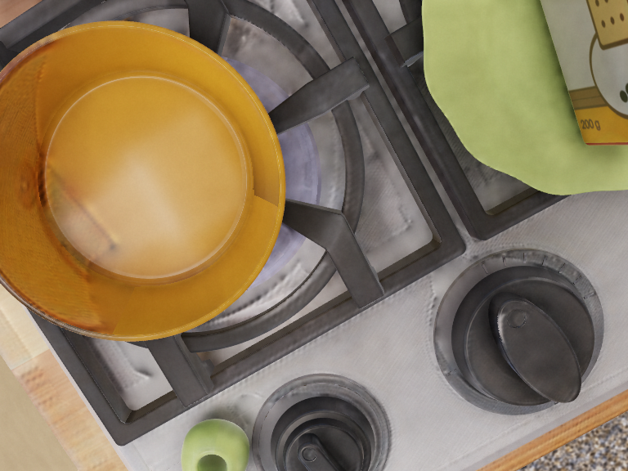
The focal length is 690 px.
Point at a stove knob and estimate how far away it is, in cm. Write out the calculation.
Pixel: (514, 357)
Edges: (456, 313), (591, 357)
Span in the image = √((591 - 456)² + (357 - 313)²) = 142 px
Real span ≈ 4.6 cm
Distance = focal length · real span / span in the image = 690 · 4.6 / 142 = 22.4 cm
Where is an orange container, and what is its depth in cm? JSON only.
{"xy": [117, 160], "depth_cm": 20.5}
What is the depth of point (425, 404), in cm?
24.2
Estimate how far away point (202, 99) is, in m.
0.20
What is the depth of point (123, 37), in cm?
17.7
